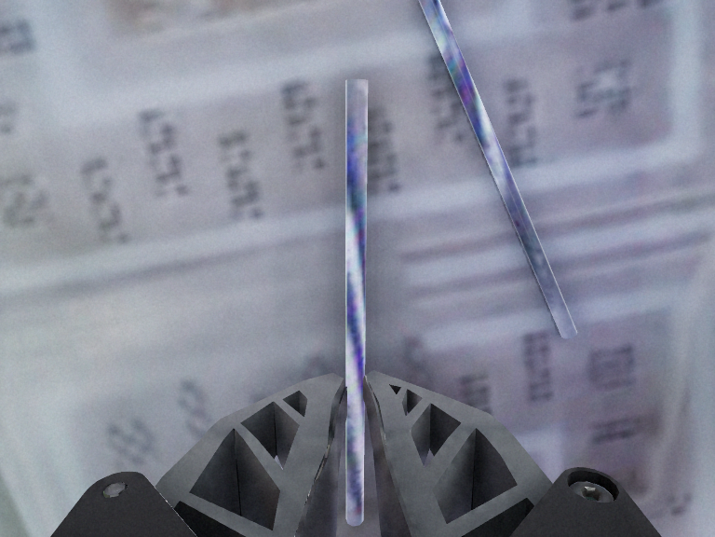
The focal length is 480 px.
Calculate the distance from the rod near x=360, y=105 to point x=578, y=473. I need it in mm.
78
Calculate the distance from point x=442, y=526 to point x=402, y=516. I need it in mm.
5
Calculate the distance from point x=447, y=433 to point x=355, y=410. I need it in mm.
34
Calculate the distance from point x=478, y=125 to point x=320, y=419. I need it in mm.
88
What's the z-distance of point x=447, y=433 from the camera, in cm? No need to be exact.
9
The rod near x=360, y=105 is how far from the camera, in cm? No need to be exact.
10
